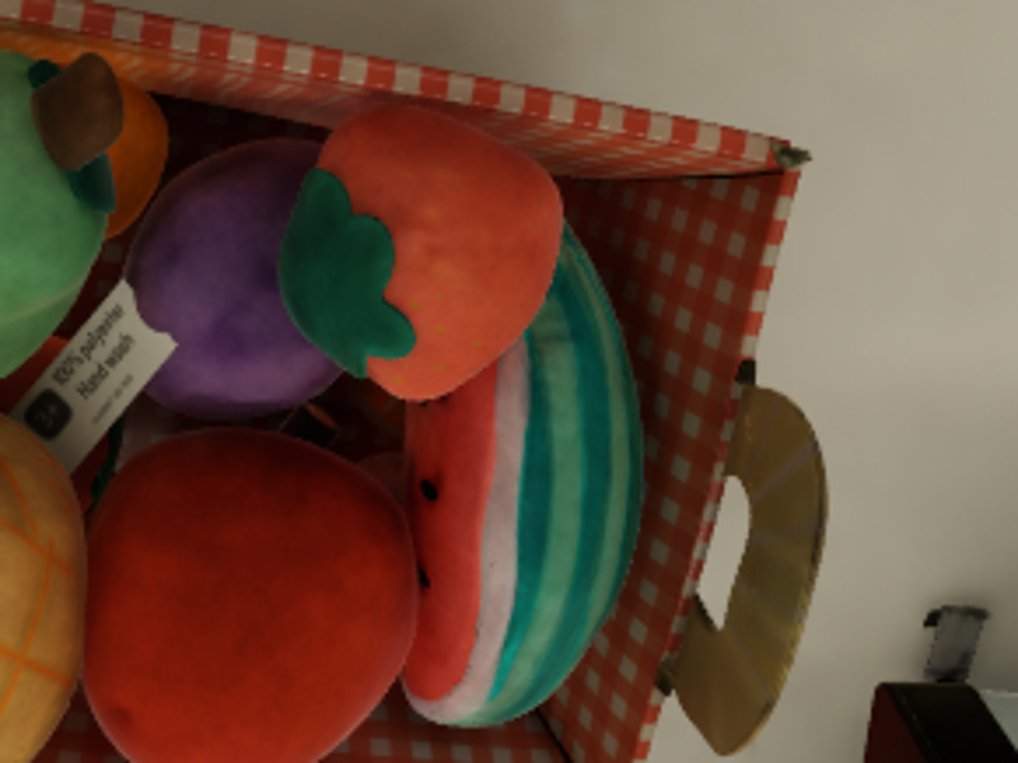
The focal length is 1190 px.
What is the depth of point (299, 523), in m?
0.25
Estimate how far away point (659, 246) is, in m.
0.28
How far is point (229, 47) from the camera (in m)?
0.22
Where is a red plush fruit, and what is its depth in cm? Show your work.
Position in the image: (218, 600)
Endpoints: (84, 610), (416, 619)
Size in pixels = √((416 − 84)² + (619 − 610)²) = 332 px
Real size ≈ 7.2 cm
Distance from the camera = focal length × real size / size in pixels = 1190 × 7.2 / 332 = 25.8 cm
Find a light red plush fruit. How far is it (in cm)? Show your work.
Position in the image: (481, 222)
Endpoints: (355, 377), (478, 130)
Size in pixels = √((478 − 355)² + (377 − 130)²) = 276 px
Real size ≈ 5.3 cm
Distance from the camera = focal length × real size / size in pixels = 1190 × 5.3 / 276 = 22.9 cm
